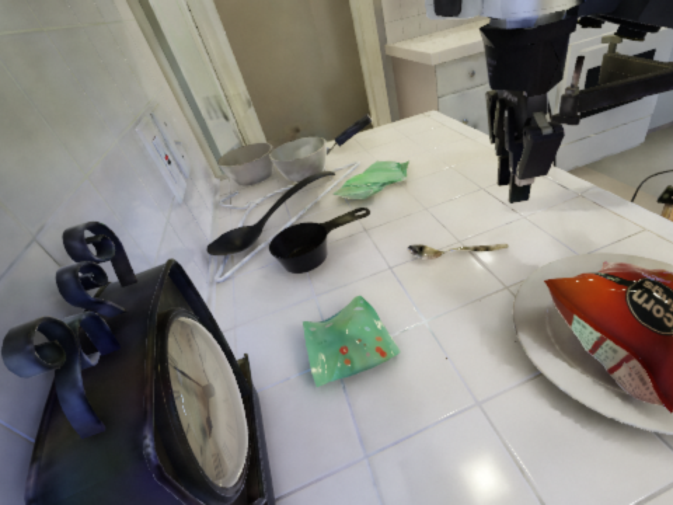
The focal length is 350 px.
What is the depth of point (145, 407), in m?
0.167
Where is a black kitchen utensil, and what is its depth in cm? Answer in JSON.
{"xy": [288, 251], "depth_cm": 56.6}
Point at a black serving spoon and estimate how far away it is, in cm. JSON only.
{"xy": [248, 237], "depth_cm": 62.0}
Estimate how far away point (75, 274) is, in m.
0.185
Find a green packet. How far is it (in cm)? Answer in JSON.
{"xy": [335, 358], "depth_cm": 37.2}
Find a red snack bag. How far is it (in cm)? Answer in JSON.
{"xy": [617, 312], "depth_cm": 29.1}
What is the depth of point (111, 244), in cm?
22.4
